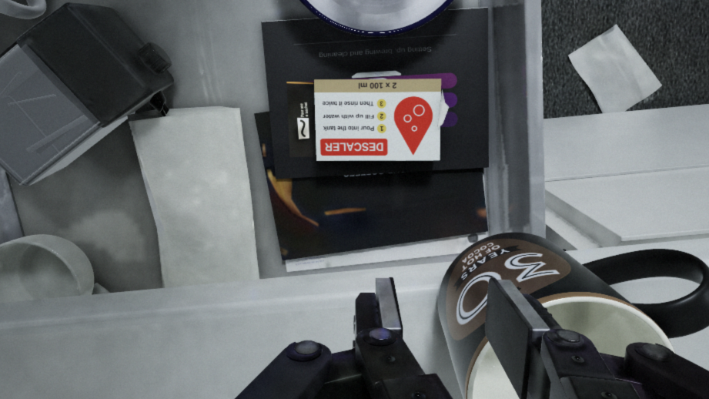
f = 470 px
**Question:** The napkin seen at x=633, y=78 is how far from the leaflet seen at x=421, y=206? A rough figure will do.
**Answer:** roughly 92 centimetres

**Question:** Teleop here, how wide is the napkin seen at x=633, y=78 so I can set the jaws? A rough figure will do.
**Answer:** roughly 14 centimetres

